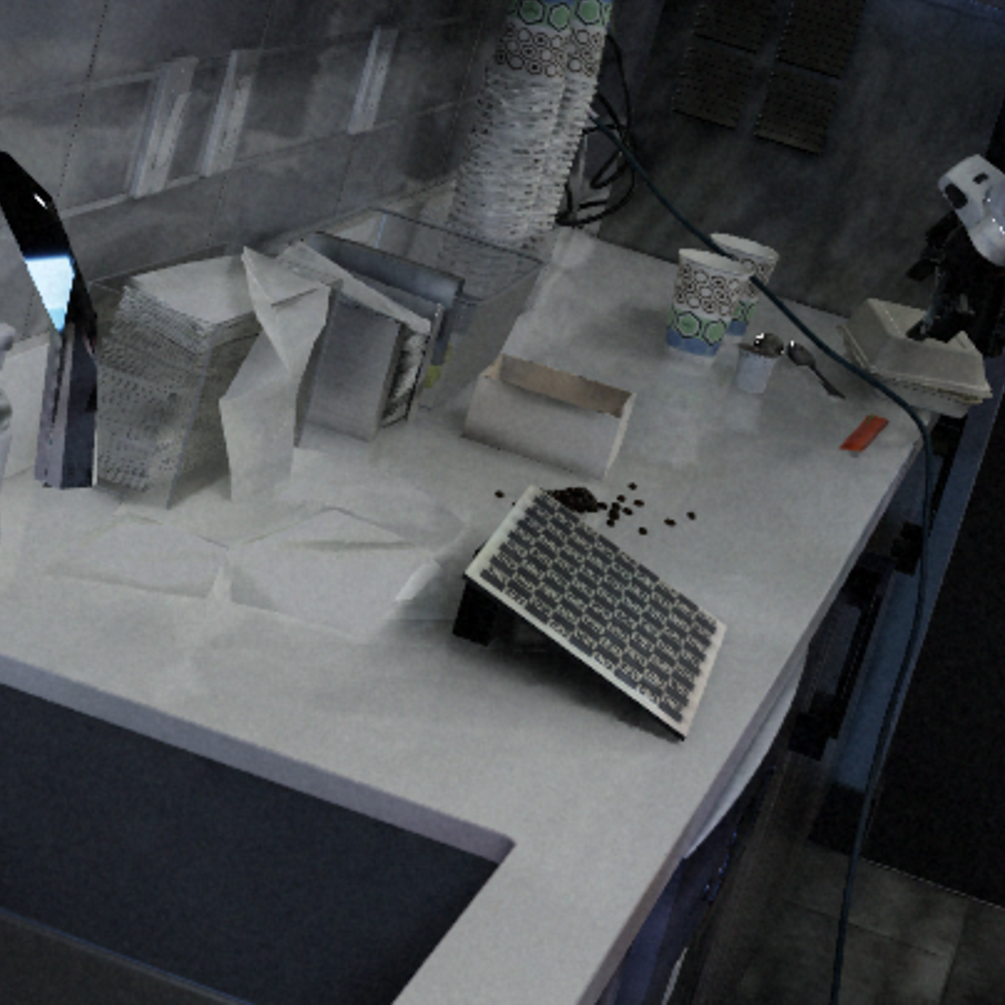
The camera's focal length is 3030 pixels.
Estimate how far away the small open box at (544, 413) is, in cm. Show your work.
Real size ≈ 14.2 cm
Edge pixels: (475, 392), (621, 437)
Size in pixels = √((621 - 475)² + (437 - 392)²) = 153 px
Depth = focal length × real size / size in pixels = 3030 × 14.2 / 153 = 281.2 cm
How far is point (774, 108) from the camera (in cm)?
398.5
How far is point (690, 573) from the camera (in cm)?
259.8
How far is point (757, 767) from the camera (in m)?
2.342
